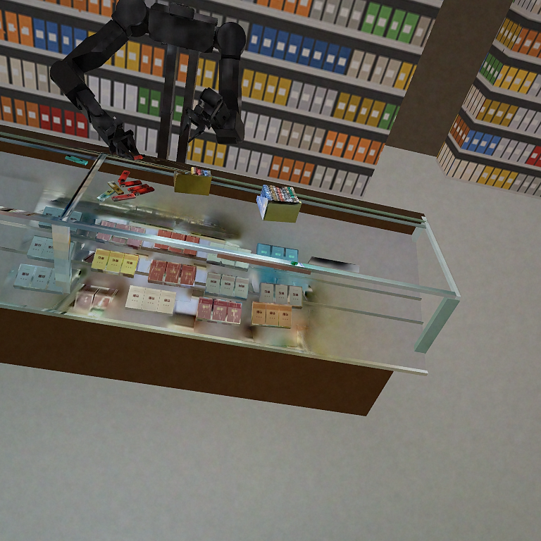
Find the real distance, not the image one, between the cream packs at (x=136, y=293) and the light grey packs at (x=296, y=292). (in m) -> About 0.60 meters.
Find the real distance, not the image one, between the spot at pixel (x=144, y=3) and the grey rectangular slab at (x=344, y=266). (in m) -> About 1.30 meters.
Find the real distance, not the image one, between the orange packs at (x=267, y=313) and the spot at pixel (x=116, y=42). (in m) -> About 1.23 meters.
Find the real distance, not the image one, between the yellow lighter display box at (x=188, y=183) and the spot at pixel (x=63, y=89). (in m) -> About 0.61 meters.
